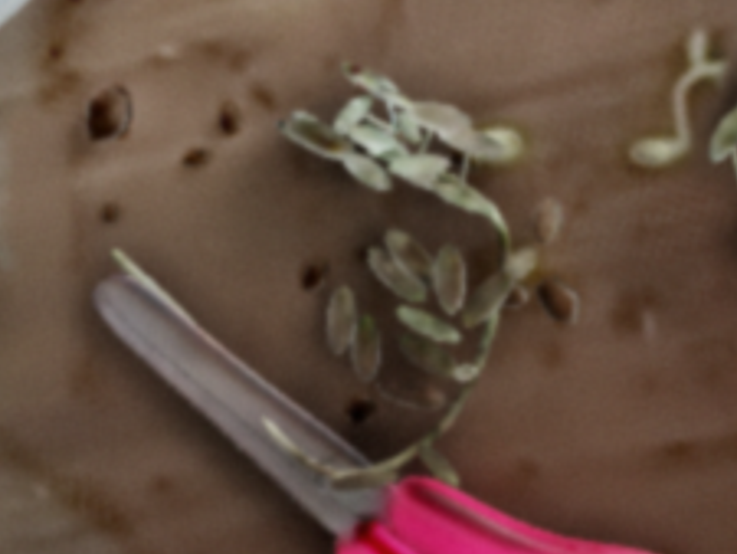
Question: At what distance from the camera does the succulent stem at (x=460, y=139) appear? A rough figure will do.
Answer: About 12 inches.

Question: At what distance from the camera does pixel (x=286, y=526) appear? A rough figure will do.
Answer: About 14 inches.

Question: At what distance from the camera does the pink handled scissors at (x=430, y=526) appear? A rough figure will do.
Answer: About 13 inches.

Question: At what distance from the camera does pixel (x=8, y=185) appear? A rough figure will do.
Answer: About 13 inches.

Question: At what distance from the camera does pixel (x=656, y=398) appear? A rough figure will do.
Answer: About 14 inches.

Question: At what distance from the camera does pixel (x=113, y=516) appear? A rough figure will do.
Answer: About 14 inches.

